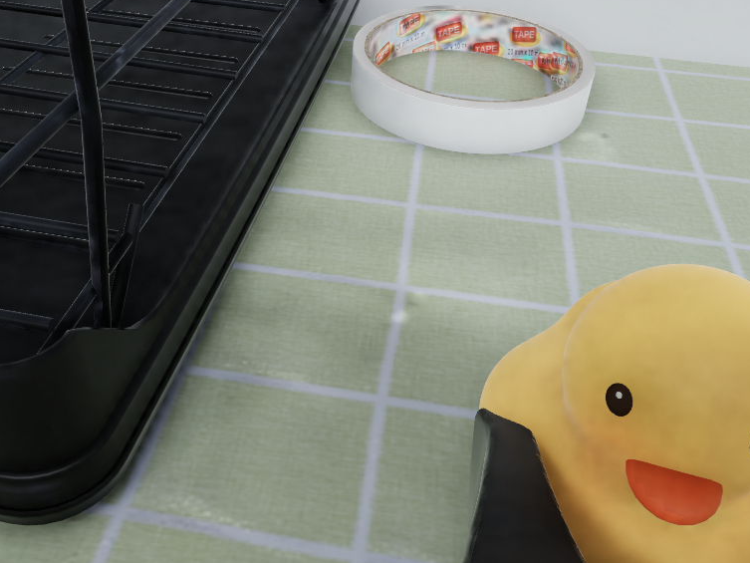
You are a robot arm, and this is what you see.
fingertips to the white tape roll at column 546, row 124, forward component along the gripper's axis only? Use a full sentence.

Projected onto the approach axis, the distance from the fingertips to the white tape roll at column 546, row 124 comes to 159 mm.

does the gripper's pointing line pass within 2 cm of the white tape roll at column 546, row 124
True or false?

false

